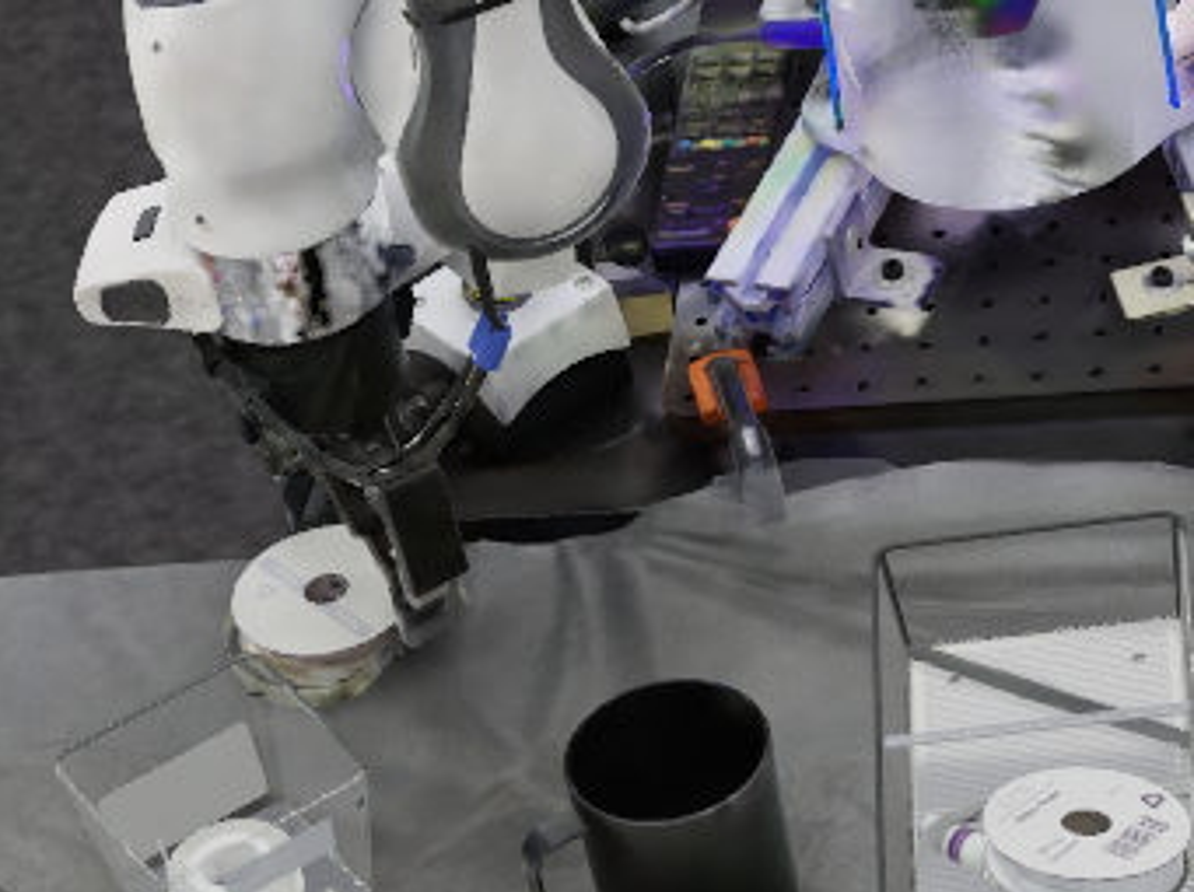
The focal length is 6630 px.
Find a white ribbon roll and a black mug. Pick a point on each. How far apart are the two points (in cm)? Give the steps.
White ribbon roll: pixel (1041, 827), depth ~ 261.3 cm
Black mug: pixel (705, 785), depth ~ 265.2 cm
Difference across the image ~ 13.1 cm
Depth difference = 265.2 - 261.3 = 3.9 cm
Straight-line distance = sqrt(difference across the image**2 + depth difference**2) = sqrt(13.1**2 + 3.9**2) = 13.7 cm
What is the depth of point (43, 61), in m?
4.460
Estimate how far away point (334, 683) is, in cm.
281.9
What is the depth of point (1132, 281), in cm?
288.3
